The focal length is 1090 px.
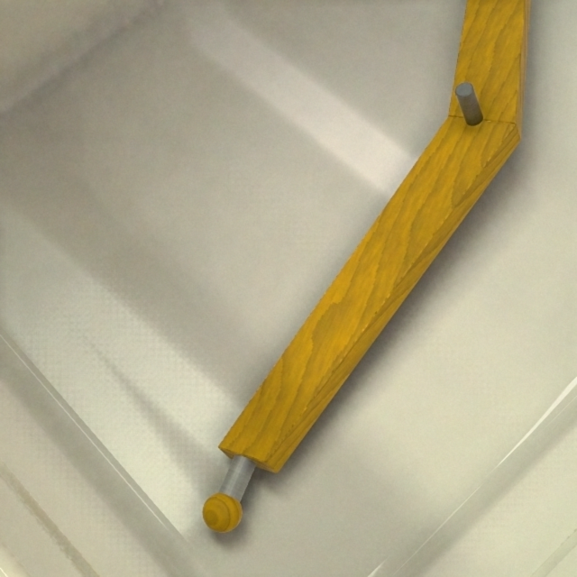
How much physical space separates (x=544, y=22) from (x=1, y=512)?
10.69 inches

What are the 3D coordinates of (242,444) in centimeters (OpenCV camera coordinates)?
(-1.2, 4.0, 27.6)

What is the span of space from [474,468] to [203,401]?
74 mm

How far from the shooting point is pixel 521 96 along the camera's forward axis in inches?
12.03

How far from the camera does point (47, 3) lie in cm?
31.1

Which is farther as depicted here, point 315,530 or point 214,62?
point 214,62

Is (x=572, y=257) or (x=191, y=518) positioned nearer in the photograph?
(x=191, y=518)

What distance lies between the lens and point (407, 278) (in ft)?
0.939

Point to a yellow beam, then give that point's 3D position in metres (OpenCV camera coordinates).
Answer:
(334, 346), at (0.012, 0.015, 0.281)

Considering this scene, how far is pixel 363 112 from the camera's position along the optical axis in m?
0.325

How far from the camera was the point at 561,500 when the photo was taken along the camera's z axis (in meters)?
0.174

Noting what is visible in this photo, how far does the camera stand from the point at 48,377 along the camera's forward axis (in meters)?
0.292

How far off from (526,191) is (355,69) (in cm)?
6.4

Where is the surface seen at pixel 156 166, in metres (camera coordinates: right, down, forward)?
(-0.038, -0.036, 0.317)

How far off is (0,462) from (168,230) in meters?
0.175

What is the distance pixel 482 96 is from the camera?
0.999 ft

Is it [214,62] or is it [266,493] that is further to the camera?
[214,62]

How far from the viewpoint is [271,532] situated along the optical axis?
27.8 centimetres
